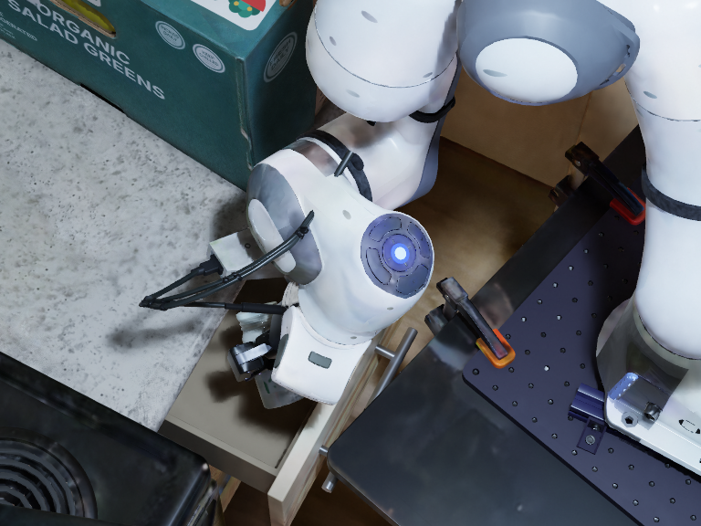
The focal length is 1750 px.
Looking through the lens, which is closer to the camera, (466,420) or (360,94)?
(360,94)

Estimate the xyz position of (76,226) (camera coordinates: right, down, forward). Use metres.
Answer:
(-0.286, -0.038, 1.817)

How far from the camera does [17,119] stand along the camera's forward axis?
1.866 m

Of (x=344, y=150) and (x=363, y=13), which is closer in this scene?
(x=363, y=13)

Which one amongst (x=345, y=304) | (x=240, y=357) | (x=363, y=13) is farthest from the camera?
(x=240, y=357)

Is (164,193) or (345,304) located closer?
(345,304)

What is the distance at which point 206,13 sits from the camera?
158.7 centimetres

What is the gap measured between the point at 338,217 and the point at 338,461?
35.9 cm

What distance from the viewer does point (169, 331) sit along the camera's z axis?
1773 millimetres

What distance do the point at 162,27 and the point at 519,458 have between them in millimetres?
548

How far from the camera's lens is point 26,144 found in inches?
72.98

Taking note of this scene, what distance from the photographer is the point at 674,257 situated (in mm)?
1341

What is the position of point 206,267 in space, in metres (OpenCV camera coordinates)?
(-0.130, 0.004, 1.583)

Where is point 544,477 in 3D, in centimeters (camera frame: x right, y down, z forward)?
(19.1, 21.1, 172.6)

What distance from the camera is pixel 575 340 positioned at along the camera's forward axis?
177.1 centimetres

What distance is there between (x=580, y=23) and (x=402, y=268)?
374 millimetres

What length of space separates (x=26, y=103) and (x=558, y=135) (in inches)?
36.31

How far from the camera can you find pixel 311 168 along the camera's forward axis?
1481mm

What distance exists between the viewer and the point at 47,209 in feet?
5.985

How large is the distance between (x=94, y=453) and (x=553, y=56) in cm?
73.5

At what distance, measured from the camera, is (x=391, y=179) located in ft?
4.962

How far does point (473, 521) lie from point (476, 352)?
0.177 meters

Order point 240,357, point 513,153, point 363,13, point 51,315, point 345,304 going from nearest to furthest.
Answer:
point 363,13 < point 345,304 < point 240,357 < point 51,315 < point 513,153
